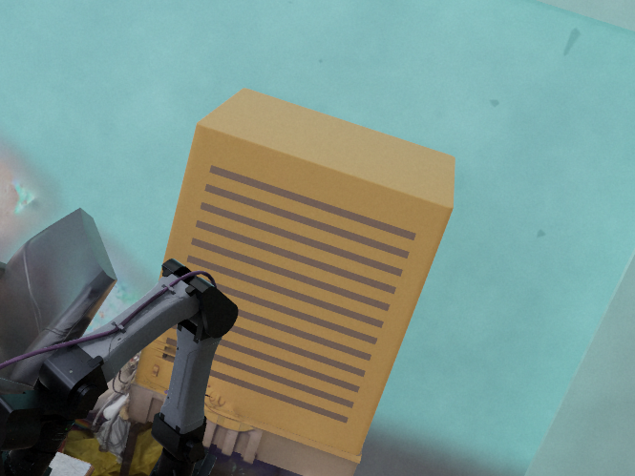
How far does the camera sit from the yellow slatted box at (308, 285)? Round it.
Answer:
2.1 meters
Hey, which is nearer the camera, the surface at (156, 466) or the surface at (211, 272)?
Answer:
the surface at (156, 466)
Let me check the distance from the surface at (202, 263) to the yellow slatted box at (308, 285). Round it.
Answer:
0.3 meters
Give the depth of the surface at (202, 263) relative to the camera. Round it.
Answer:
2.1 meters
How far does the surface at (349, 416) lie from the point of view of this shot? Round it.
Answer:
2.2 meters
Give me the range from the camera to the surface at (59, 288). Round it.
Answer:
1.9 meters
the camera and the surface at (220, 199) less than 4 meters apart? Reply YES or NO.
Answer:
YES
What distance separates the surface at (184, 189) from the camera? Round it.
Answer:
2.0 meters
